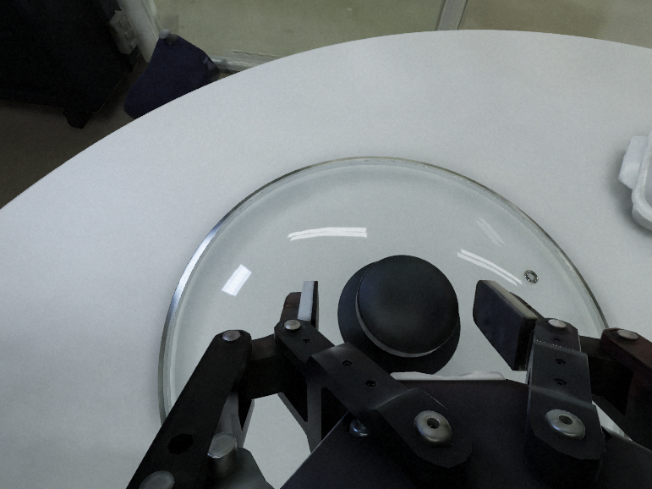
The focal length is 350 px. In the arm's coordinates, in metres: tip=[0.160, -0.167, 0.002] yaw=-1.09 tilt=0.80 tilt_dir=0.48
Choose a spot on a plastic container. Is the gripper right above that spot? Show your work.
Plastic container: pixel (638, 147)
Going straight down, the gripper lands at: (389, 300)
Error right in the image: about 0.195 m
Error up in the image: about 0.121 m
Image right, in the arm's axes = (cos(yaw), sin(yaw)) = (cos(-1.09), sin(-1.09)) = (0.462, -0.887)
Image up, in the arm's axes = (-sin(yaw), cos(yaw)) = (0.887, 0.462)
Move = error right * image right + error up * image up = 0.195 * (0.462, -0.887) + 0.121 * (0.887, 0.462) = (0.197, -0.117) m
Target = tip + move = (0.160, -0.167) + (0.197, -0.117) = (0.357, -0.284) m
Distance to move = sqrt(0.197^2 + (-0.117)^2) = 0.229 m
Lined up (within 0.02 m)? 0.229 >= 0.02, so no
